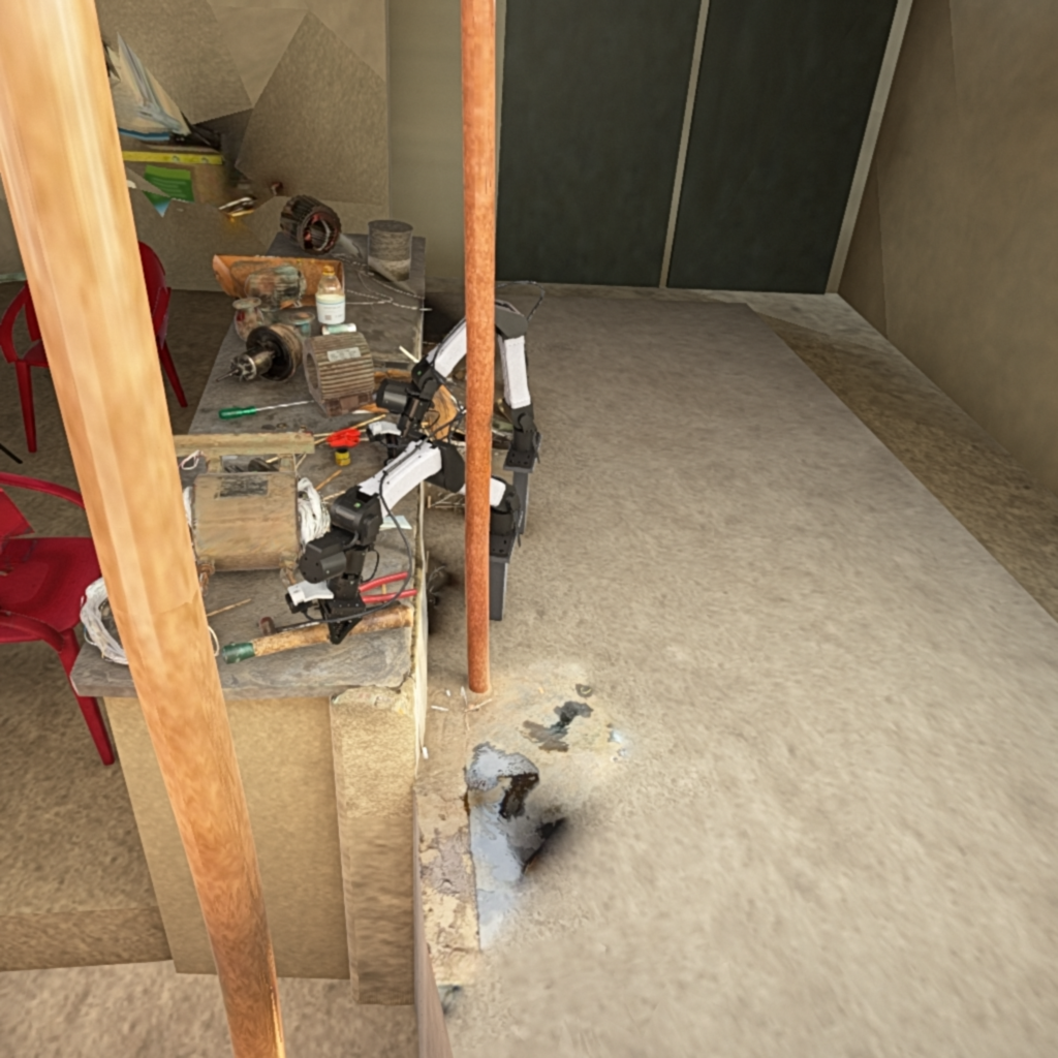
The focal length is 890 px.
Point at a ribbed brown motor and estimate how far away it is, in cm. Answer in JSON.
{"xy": [334, 386], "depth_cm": 250.1}
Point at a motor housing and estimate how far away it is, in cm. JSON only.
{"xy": [251, 529], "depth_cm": 178.2}
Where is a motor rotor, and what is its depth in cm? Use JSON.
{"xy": [266, 361], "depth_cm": 259.8}
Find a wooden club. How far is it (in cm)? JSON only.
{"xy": [284, 639], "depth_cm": 162.0}
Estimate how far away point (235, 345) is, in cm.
291.7
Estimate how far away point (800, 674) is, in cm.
212.7
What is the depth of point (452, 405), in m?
2.834
